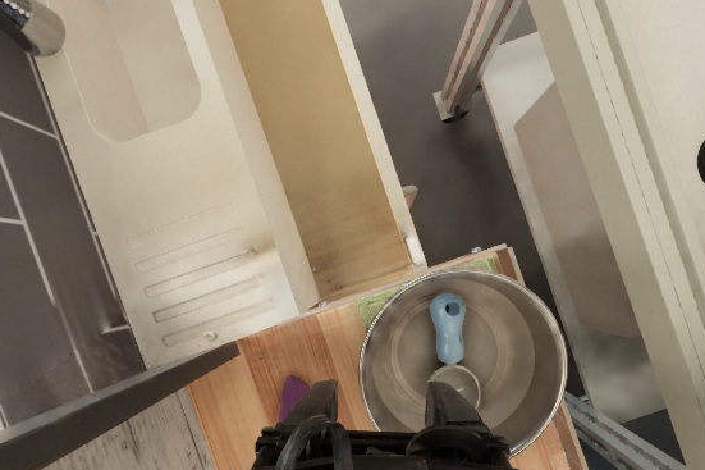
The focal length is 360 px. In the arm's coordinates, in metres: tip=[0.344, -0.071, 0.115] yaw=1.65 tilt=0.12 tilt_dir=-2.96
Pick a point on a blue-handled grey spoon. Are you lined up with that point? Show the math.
Blue-handled grey spoon: at (457, 307)
Where the gripper would land: (380, 367)
Error right in the picture ≈ 0.050 m
Error up in the picture ≈ 0.042 m
Picture right, in the arm's axes = (cos(yaw), sin(yaw)) = (cos(1.65), sin(1.65)) = (-0.079, 0.997)
Picture up, in the arm's axes = (-sin(yaw), cos(yaw)) = (-0.997, -0.079)
Move = error right × picture right + error up × picture up = 0.050 × (-0.079, 0.997) + 0.042 × (-0.997, -0.079) = (-0.046, 0.047) m
Target = tip + move = (0.344, -0.071) + (-0.046, 0.047) = (0.298, -0.024) m
Distance to move = √((-0.046)² + 0.047²) = 0.066 m
Lined up (within 0.02 m)? 0.066 ≥ 0.02, so no
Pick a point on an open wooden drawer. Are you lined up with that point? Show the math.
Open wooden drawer: at (355, 67)
Where the gripper would land: (380, 367)
Error right in the picture ≈ -0.024 m
Error up in the picture ≈ 0.256 m
Picture right, in the arm's axes = (cos(yaw), sin(yaw)) = (cos(1.65), sin(1.65)) = (-0.079, 0.997)
Picture up, in the arm's axes = (-sin(yaw), cos(yaw)) = (-0.997, -0.079)
Move = error right × picture right + error up × picture up = -0.024 × (-0.079, 0.997) + 0.256 × (-0.997, -0.079) = (-0.253, -0.044) m
Target = tip + move = (0.344, -0.071) + (-0.253, -0.044) = (0.091, -0.115) m
Distance to move = √((-0.253)² + (-0.044)²) = 0.257 m
Lined up (within 0.02 m)? 0.257 ≥ 0.02, so no
